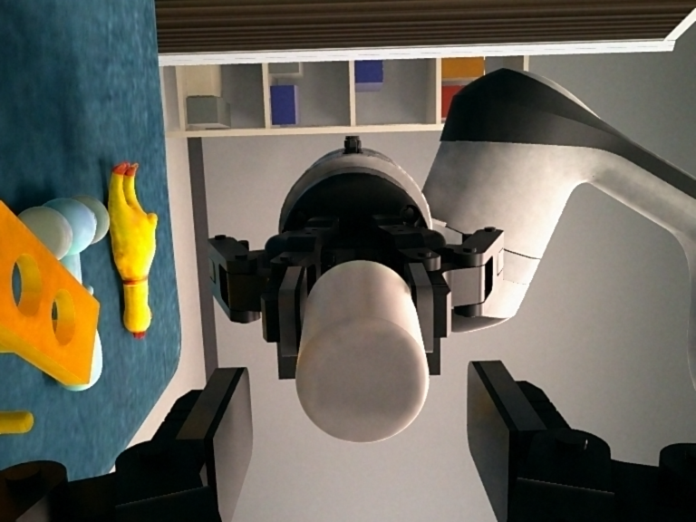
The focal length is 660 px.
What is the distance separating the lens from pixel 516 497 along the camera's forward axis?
0.083 m

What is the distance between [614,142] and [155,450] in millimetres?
390

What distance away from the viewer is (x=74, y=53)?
1.602 ft

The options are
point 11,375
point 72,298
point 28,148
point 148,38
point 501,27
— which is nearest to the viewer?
point 72,298

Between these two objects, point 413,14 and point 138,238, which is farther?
point 413,14

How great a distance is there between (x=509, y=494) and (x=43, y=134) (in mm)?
412

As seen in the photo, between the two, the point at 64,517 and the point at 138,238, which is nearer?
the point at 64,517

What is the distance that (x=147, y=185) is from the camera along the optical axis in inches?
25.66

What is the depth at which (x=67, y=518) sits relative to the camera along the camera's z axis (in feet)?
0.322

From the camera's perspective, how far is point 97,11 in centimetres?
53.5

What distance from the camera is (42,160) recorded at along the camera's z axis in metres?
0.431

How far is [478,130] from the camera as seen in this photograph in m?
0.422

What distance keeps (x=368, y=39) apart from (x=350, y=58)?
80mm

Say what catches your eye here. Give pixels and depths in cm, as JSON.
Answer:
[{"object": "yellow test tube rack", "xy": [24, 334], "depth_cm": 22.5}, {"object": "yellow rubber chicken", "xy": [122, 216], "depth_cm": 53.8}, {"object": "white cup", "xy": [352, 312], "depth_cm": 16.6}]

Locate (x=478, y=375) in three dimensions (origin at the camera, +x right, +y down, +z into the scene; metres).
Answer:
(0.027, 0.024, 0.138)

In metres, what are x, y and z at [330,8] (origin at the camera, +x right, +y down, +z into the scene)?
(-0.039, -0.561, 1.462)

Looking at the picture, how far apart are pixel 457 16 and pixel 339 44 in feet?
0.991

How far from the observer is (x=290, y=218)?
328 millimetres
